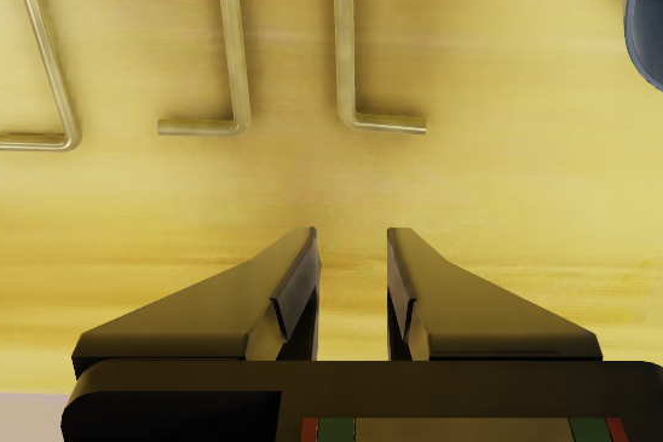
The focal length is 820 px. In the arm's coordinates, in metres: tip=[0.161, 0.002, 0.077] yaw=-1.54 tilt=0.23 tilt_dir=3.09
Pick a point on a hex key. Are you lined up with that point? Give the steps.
Hex key: at (11, 142)
Where the gripper would land: (364, 46)
Gap right in the picture ≈ -0.110 m
Gap up in the picture ≈ -0.033 m
Picture right, in the arm's axes = (cos(yaw), sin(yaw)) = (cos(-1.54), sin(-1.54)) = (0.031, -1.000)
Picture up, in the arm's axes = (-sin(yaw), cos(yaw)) = (1.000, 0.031)
Move = gap right * picture right + gap up * picture up = -0.110 * (0.031, -1.000) + (-0.033) * (1.000, 0.031) = (-0.036, 0.109) m
Target = tip + move = (0.161, 0.002) + (-0.036, 0.109) = (0.125, 0.111) m
Length of the move = sqrt((-0.036)^2 + 0.109^2) = 0.115 m
Lined up (within 0.02 m)? 0.115 >= 0.02, so no
